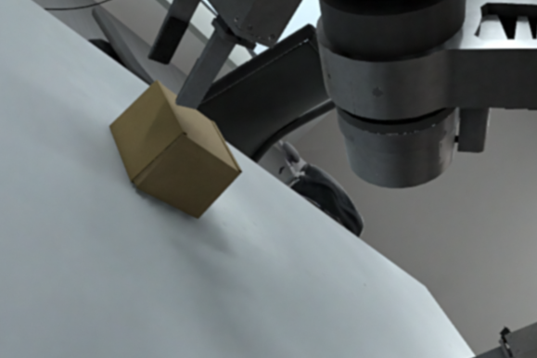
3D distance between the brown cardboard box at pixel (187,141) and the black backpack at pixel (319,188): 5 feet.
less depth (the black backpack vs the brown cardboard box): The brown cardboard box.
